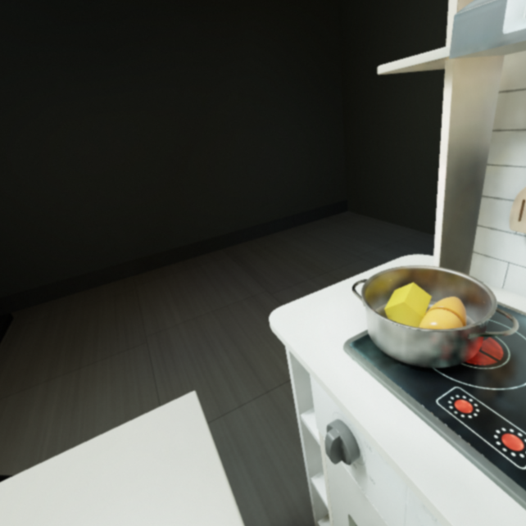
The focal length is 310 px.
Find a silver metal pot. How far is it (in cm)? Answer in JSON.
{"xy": [464, 348], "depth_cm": 26.9}
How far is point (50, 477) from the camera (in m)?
0.372
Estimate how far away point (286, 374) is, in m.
1.057
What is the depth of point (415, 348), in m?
0.273
